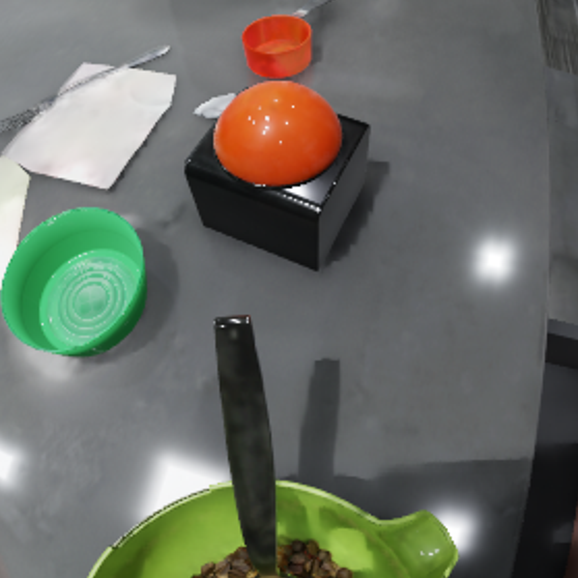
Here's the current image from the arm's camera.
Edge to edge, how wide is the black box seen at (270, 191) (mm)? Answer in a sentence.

To fit around the black box seen at (270, 191), the fingers should spread 123 mm.

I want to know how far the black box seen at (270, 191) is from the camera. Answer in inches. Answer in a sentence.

The distance between the lens and the black box seen at (270, 191) is 12.9 in.

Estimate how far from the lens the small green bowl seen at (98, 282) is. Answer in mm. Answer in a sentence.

In this image, the depth of the small green bowl seen at (98, 282) is roughly 387 mm.

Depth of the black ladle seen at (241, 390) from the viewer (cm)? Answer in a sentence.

The z-distance from the camera to the black ladle seen at (241, 390) is 22.6 cm.

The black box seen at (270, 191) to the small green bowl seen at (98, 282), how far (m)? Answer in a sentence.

Going straight from the black box seen at (270, 191) to the small green bowl seen at (98, 282) covers 0.166 m.

